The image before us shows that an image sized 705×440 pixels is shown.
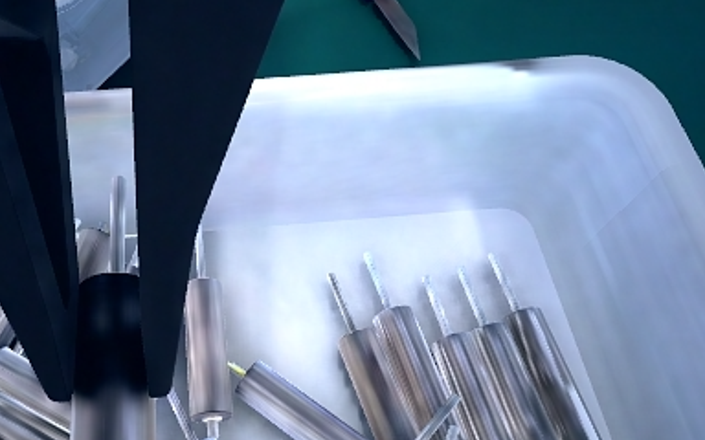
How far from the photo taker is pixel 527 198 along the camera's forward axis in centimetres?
27.8

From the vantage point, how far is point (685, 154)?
0.749 feet

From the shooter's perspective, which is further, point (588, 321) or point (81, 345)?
point (588, 321)

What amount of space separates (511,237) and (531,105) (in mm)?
55

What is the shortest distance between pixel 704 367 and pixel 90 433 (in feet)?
0.605

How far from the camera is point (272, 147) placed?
0.227m

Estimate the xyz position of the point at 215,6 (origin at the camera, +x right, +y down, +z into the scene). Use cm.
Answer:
(-1.5, -2.3, 6.7)

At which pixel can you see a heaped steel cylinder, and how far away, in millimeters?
[581,435], 213 millimeters

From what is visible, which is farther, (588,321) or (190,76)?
(588,321)

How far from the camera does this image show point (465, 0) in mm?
354

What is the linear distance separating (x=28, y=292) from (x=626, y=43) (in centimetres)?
34.0

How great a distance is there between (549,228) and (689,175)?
57mm

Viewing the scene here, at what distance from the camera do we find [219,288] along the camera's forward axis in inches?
8.63

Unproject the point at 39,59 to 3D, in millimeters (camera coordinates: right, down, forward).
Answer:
(-56, -29, 105)

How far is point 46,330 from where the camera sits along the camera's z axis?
0.084m

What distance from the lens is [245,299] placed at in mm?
232

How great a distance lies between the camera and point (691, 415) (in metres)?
0.209
